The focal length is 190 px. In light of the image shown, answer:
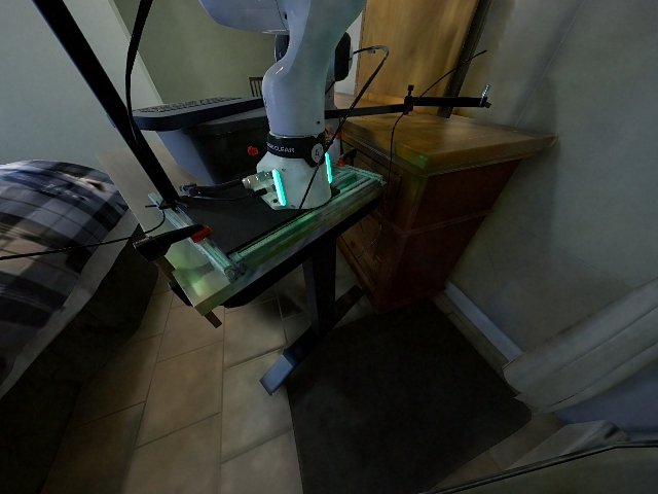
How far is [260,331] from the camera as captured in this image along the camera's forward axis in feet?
3.316

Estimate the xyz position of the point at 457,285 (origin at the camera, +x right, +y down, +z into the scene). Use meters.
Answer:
(0.716, 0.216, 1.079)

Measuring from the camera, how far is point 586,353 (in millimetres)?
497

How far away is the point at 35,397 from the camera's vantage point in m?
0.628

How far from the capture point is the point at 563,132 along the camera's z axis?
0.575 meters

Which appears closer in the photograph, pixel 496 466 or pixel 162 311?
pixel 496 466

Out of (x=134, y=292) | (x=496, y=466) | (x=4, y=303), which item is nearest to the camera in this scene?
(x=4, y=303)

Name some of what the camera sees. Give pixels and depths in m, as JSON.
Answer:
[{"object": "keyboard", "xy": [160, 118], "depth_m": 0.369}]

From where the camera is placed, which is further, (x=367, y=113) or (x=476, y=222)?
(x=476, y=222)

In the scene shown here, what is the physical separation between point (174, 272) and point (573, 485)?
0.864m

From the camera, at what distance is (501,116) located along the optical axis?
0.707 meters

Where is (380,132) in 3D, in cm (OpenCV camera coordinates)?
(17.2, -38.0, 63.9)

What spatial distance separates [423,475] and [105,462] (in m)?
1.102

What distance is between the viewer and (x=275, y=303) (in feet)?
3.722

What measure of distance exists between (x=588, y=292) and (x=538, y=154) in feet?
1.534

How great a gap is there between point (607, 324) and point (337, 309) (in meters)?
0.809

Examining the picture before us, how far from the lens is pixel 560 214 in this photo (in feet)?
2.046

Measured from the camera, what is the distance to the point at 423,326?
1008mm
